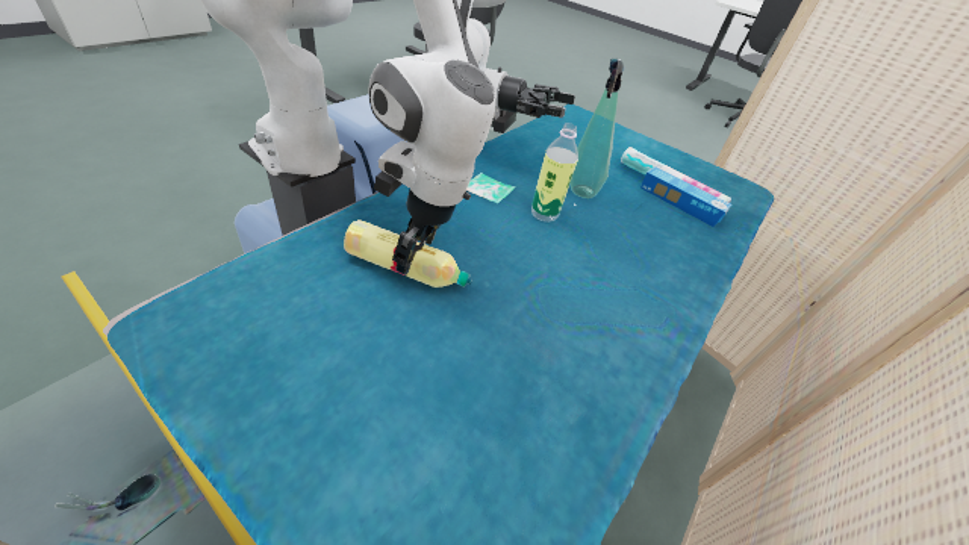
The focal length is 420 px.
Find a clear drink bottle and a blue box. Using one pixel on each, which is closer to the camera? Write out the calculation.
Clear drink bottle: pixel (551, 183), depth: about 87.4 cm
Blue box: pixel (668, 186), depth: about 106.1 cm
Compare the depths: 87.4 < 106.1
Answer: clear drink bottle
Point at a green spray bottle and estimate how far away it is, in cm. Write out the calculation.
Position in the image: (595, 140)
Edges: (585, 198), (614, 59)
Size in the image = sqrt((614 - 585)^2 + (198 - 59)^2) = 142 px
Actual size: about 30.9 cm
Distance from the camera = focal length * actual size / size in the image = 420 * 30.9 / 142 = 91.4 cm
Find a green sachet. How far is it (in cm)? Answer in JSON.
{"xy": [486, 185], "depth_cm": 101.1}
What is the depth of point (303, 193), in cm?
92.9
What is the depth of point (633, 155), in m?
1.160
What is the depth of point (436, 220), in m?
0.641
